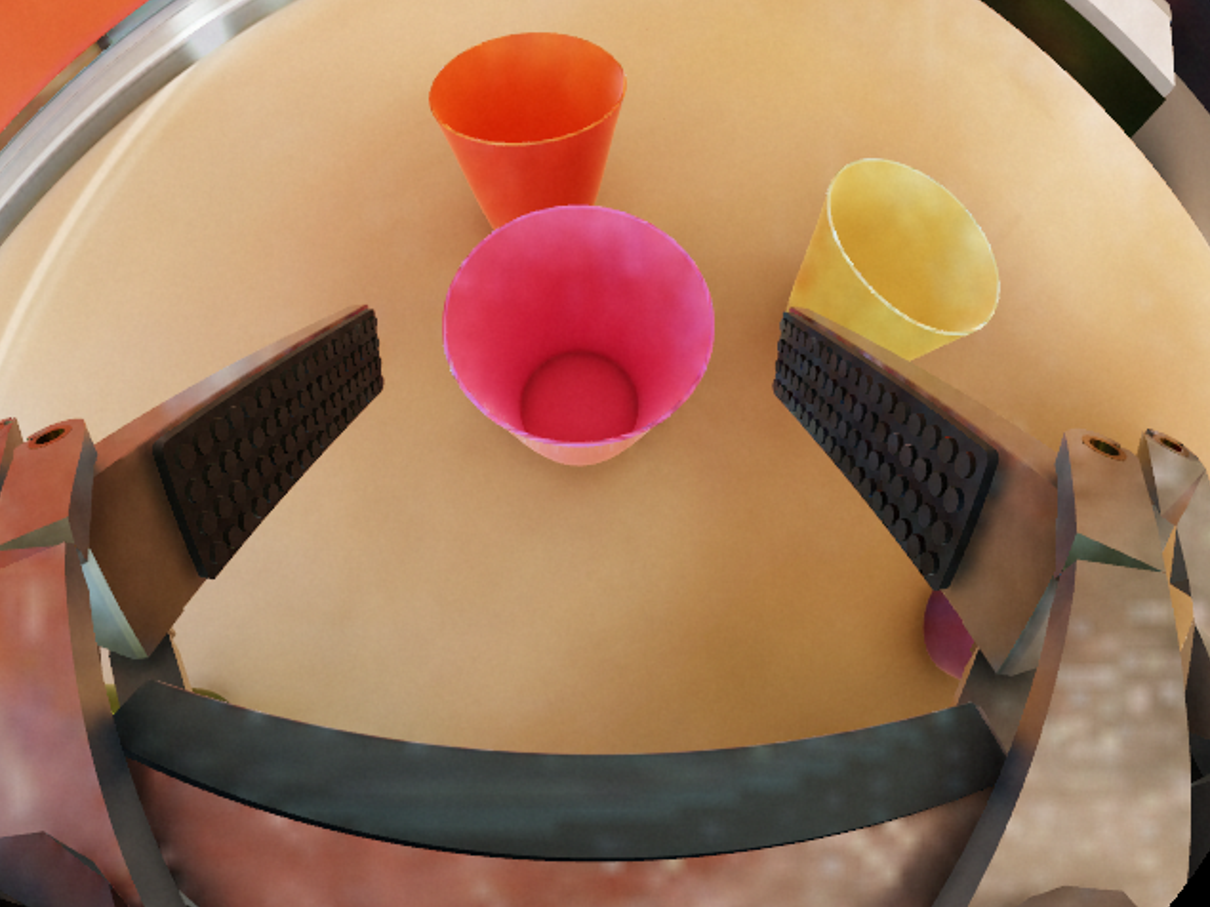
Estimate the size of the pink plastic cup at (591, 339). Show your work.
Real size ≈ 8.0 cm
Edges: (487, 235), (668, 416)
Size in pixels = sqrt((668 - 487)^2 + (416 - 235)^2) = 256 px
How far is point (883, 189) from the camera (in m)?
0.176
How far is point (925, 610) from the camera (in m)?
0.194
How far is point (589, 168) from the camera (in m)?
0.194
